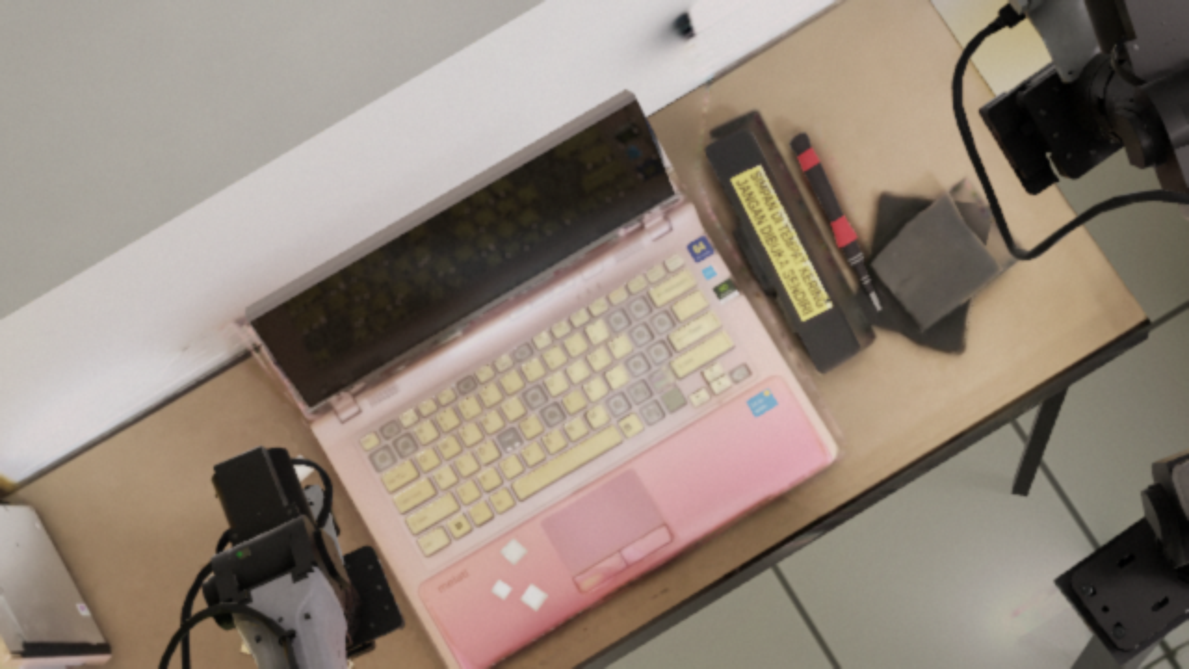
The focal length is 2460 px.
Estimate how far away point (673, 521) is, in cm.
188.3
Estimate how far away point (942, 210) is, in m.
1.923
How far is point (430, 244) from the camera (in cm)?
176.2
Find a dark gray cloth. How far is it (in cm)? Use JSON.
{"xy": [959, 320], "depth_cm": 191.5}
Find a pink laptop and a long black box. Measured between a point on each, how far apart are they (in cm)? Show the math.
Pink laptop: at (478, 424), depth ≈ 190.9 cm
Long black box: at (771, 244), depth ≈ 192.8 cm
Offset across the image ≈ 26.8 cm
Depth offset = 192.8 - 190.9 = 1.9 cm
Straight-line distance = sqrt(offset across the image^2 + depth offset^2) = sqrt(26.8^2 + 1.9^2) = 26.9 cm
